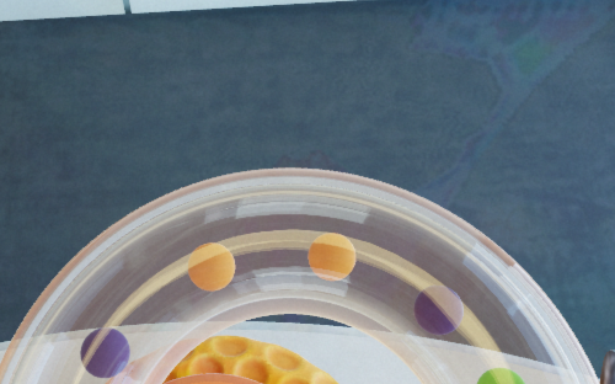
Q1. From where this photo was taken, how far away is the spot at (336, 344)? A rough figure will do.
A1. 0.34 meters, roughly.

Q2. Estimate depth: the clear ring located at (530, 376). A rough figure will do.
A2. Looks like 0.11 meters.

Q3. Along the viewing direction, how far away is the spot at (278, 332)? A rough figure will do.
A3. The depth is 0.34 meters.

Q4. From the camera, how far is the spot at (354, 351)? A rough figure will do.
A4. Estimated at 0.34 meters.

